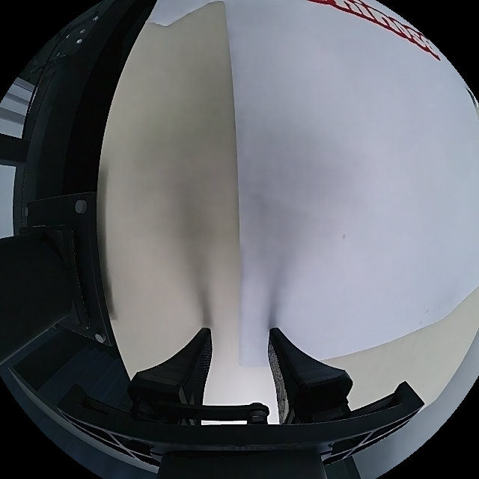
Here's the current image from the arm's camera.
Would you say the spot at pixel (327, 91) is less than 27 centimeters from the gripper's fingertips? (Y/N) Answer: Y
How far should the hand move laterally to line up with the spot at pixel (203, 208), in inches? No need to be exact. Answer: Something like 1 inch to the left.
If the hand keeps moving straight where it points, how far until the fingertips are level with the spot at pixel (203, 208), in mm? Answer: 11 millimeters in the pointing direction.
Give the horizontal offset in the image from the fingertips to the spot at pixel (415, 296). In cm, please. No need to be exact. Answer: 17 centimeters to the right, approximately.
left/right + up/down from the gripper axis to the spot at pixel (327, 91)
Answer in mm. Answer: It's 67 millimeters to the right and 186 millimeters up.
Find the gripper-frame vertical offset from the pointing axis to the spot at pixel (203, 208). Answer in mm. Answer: The gripper's vertical error to the spot at pixel (203, 208), expressed in its own frame, is 91 millimeters up.
